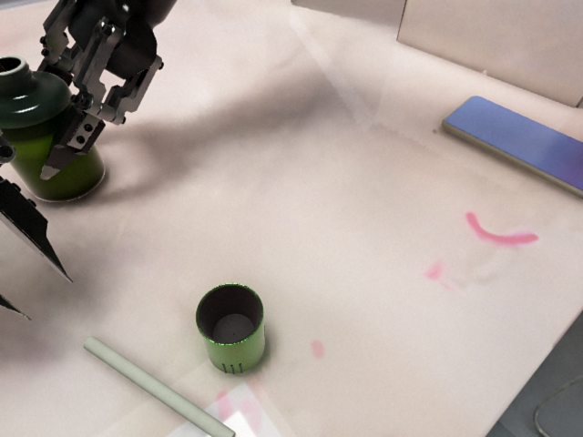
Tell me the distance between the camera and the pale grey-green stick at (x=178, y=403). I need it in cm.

about 20.2 centimetres

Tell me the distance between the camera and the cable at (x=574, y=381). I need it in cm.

about 48.3 centimetres

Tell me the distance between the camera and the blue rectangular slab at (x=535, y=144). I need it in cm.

about 35.8 centimetres

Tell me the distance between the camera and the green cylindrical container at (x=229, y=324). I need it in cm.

about 22.3 centimetres

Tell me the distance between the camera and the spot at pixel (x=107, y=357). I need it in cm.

about 21.6 centimetres

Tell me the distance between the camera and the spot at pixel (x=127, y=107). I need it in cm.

about 25.2 centimetres

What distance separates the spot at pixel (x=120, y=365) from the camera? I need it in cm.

about 21.4 centimetres

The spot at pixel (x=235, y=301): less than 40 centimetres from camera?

yes

